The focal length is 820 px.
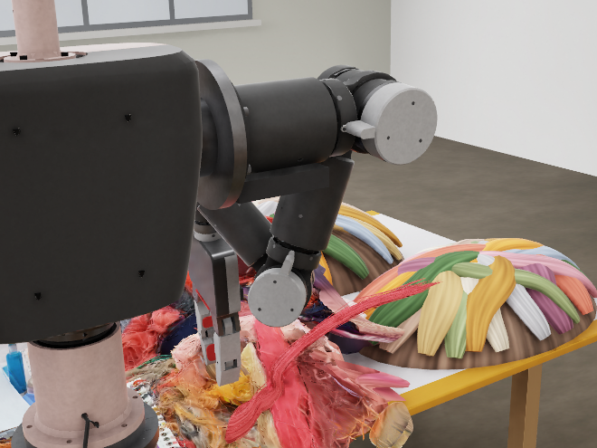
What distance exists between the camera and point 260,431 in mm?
1365

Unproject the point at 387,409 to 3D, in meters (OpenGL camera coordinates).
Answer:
(0.149, -0.310, -1.369)

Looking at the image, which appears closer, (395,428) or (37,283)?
(37,283)

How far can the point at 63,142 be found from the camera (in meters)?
0.74

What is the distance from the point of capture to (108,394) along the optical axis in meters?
0.88

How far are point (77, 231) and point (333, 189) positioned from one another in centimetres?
39.4

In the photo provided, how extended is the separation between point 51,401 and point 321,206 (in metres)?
0.41

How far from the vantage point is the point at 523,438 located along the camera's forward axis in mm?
2022

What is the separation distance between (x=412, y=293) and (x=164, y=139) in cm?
77.3

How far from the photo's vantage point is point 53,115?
72.6 centimetres

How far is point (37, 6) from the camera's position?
2.519 ft

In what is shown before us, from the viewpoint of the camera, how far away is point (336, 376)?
4.371 ft

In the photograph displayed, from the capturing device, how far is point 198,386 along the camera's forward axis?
1.43m

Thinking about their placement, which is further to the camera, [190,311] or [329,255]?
[329,255]

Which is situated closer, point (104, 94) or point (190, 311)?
point (104, 94)

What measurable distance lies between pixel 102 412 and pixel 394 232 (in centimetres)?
163.9

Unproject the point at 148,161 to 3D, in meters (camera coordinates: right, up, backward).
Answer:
(-0.144, 0.060, -0.786)
